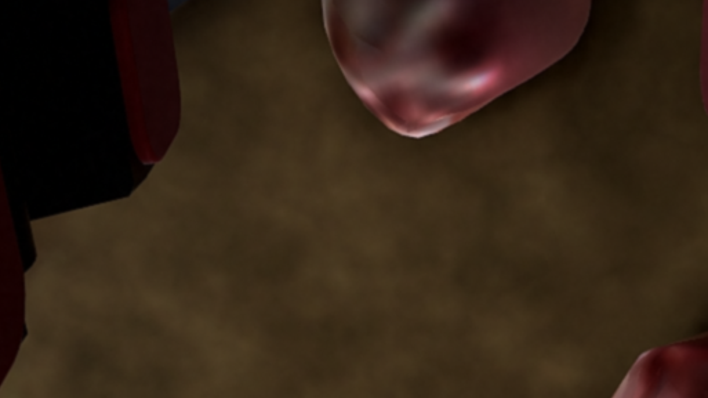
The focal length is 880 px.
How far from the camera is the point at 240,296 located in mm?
274

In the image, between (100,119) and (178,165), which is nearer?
(100,119)

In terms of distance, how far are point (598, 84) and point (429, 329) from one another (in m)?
0.09

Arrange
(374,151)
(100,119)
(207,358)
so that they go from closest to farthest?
(100,119), (374,151), (207,358)

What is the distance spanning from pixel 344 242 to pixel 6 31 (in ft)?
0.49

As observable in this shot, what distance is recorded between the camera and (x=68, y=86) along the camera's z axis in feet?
0.45

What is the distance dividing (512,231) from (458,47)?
6.9 cm

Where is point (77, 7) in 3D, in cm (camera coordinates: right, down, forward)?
(-3.9, -2.7, 13.0)

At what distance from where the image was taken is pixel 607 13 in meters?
0.23

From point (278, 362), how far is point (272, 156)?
66 millimetres

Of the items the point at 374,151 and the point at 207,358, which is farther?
the point at 207,358

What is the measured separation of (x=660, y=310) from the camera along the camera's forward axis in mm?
262

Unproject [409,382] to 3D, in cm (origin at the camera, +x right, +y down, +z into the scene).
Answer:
(1.8, 5.7, 27.8)

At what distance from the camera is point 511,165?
252mm

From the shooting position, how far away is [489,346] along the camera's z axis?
27.1 centimetres

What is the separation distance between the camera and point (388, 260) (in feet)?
0.87

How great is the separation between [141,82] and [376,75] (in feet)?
0.30

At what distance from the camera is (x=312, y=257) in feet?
0.88

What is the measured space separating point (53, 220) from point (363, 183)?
0.09 meters

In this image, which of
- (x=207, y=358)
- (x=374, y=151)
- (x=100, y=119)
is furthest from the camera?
(x=207, y=358)

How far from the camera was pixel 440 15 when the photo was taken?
210 mm

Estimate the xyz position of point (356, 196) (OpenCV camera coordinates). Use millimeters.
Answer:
(1, -1, 260)
